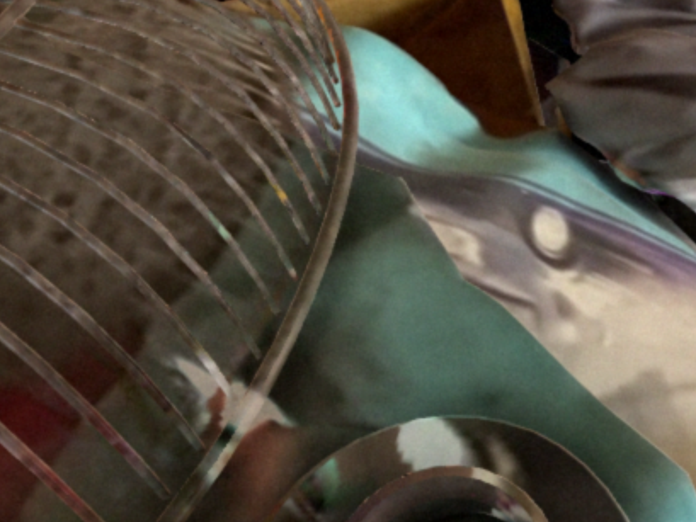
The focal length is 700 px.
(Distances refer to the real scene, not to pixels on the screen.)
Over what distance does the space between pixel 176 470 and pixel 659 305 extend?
14.5 cm

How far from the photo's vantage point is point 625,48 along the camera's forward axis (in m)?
0.261

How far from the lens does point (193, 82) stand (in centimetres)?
27.8

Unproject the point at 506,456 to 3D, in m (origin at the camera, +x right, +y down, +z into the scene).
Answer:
(0.029, 0.036, 0.128)

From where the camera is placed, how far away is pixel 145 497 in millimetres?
147

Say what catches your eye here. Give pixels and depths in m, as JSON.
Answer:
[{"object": "thick ring", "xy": [373, 497], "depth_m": 0.117}, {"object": "electric fan", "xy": [268, 369], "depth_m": 0.149}]

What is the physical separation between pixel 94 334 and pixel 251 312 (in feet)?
0.200

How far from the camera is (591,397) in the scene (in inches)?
5.87

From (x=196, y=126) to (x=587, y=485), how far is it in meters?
0.158

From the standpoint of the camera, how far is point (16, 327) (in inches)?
7.40

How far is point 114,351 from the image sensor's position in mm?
122

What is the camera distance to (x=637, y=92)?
259mm

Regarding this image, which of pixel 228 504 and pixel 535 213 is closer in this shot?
pixel 228 504

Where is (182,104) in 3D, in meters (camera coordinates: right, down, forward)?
(-0.054, -0.051, 0.230)

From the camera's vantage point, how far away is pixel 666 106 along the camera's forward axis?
0.252 m

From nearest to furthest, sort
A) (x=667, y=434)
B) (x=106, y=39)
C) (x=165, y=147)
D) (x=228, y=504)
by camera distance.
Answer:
1. (x=228, y=504)
2. (x=667, y=434)
3. (x=165, y=147)
4. (x=106, y=39)

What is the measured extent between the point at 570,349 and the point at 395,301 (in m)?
0.053

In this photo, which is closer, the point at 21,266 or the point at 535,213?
the point at 21,266
